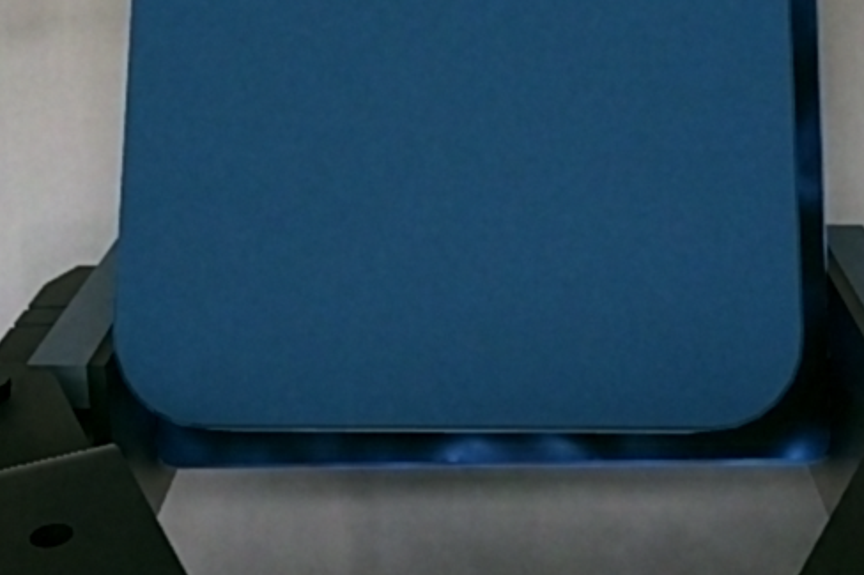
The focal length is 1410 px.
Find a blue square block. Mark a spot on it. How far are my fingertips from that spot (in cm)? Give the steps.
Where the fingertips would meet: at (494, 307), depth ≈ 15.5 cm
Blue square block: at (381, 144), depth ≈ 12.3 cm
Ahead = object depth − fingertip depth = 12.3 − 15.5 = -3.2 cm
Right of the fingertips ≈ -1.0 cm
Down from the fingertips ≈ -1.7 cm
Straight-line distance = √(ahead² + right² + down²) = √((-3.2)² + (-1.0)² + (-1.7)²) = 3.8 cm
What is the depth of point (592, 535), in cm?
16.0
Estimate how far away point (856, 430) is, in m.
0.125
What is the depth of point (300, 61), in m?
0.124
